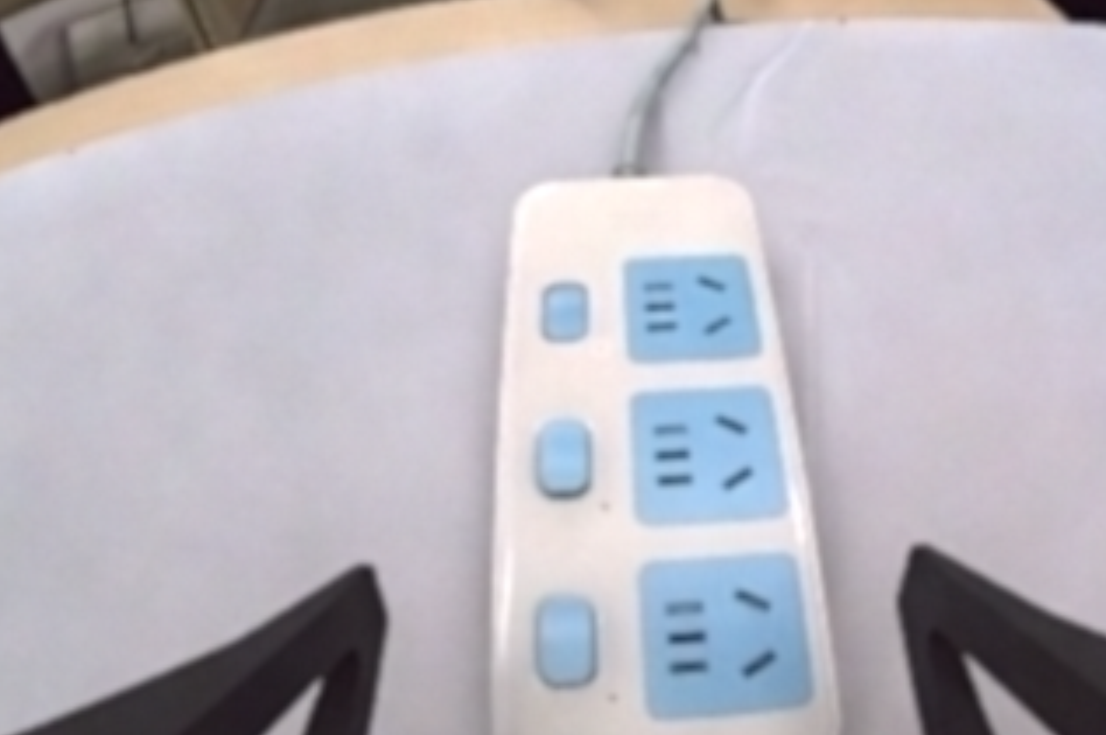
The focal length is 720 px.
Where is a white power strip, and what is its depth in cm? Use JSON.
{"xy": [670, 663], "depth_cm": 13.3}
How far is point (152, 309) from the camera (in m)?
0.228
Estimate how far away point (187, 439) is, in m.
0.197
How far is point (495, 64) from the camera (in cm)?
30.7
